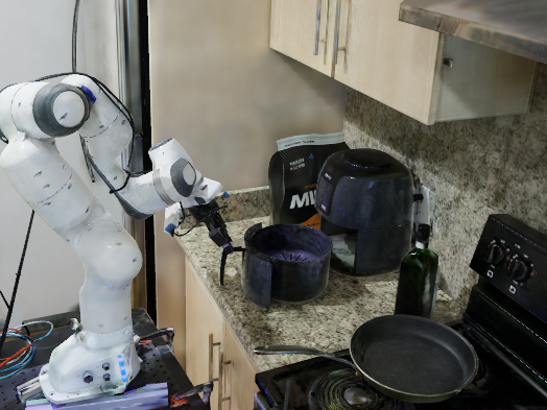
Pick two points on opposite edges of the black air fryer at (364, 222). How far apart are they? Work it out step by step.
Real size ~ 37.7 cm
Edge pixels: (364, 148), (364, 277)
Size in the image = 277 - 148 = 129 px
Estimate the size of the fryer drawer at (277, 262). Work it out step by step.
Real size ~ 25.9 cm
Edge pixels: (241, 271), (330, 251)
Size in the image = sqrt((330 - 241)**2 + (271 - 251)**2) = 91 px
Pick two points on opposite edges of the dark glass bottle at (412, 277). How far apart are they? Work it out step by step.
Real size ~ 8.9 cm
Edge pixels: (399, 276), (435, 281)
Size in the image = sqrt((435 - 399)**2 + (281 - 276)**2) = 36 px
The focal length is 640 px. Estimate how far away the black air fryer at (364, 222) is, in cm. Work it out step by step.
Depth = focal length * real size / size in the image = 640 * 37.7 / 129 = 187.0 cm
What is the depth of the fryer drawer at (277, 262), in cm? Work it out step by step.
Depth = focal length * real size / size in the image = 640 * 25.9 / 91 = 182.2 cm
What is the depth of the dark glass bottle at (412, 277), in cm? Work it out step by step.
Depth = focal length * real size / size in the image = 640 * 8.9 / 36 = 158.2 cm
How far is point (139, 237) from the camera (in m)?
2.084
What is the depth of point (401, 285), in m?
1.570
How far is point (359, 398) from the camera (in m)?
1.318
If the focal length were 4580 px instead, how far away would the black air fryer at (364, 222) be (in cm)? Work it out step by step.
Depth = focal length * real size / size in the image = 4580 * 37.7 / 129 = 1338.5 cm
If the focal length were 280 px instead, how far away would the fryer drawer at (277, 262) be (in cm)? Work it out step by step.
Depth = focal length * real size / size in the image = 280 * 25.9 / 91 = 79.7 cm
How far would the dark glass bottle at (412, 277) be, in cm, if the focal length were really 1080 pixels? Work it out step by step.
Depth = focal length * real size / size in the image = 1080 * 8.9 / 36 = 267.0 cm
